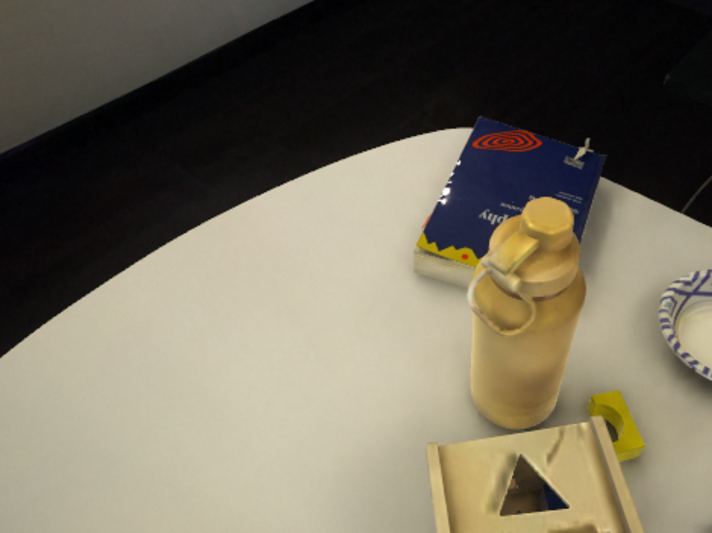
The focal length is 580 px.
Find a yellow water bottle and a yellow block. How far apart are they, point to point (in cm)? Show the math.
Yellow water bottle: at (512, 394), depth ≈ 52.7 cm
Yellow block: at (621, 420), depth ≈ 56.0 cm
Difference across the image ≈ 11.5 cm
Depth difference = 56.0 - 52.7 = 3.3 cm
Straight-line distance = sqrt(difference across the image^2 + depth difference^2) = sqrt(11.5^2 + 3.3^2) = 12.0 cm
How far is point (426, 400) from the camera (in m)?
0.610
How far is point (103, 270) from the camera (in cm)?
172.4
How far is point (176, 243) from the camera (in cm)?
76.7
